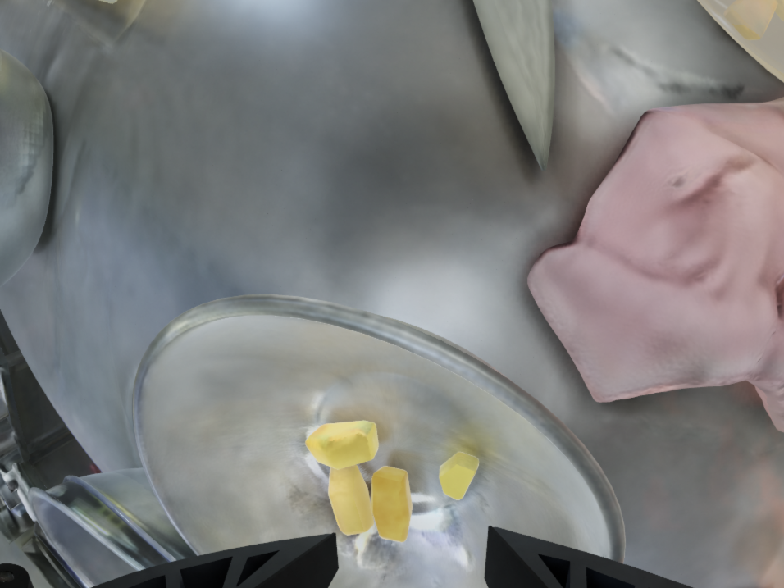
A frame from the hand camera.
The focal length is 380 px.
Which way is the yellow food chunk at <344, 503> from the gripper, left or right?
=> left
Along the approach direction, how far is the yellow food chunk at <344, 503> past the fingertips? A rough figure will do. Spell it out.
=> three inches
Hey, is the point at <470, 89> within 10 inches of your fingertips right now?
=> yes
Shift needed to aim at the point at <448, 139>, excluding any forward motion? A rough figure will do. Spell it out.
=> right zero inches and up five inches
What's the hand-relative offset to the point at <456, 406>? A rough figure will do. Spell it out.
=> right one inch, up one inch and forward three inches
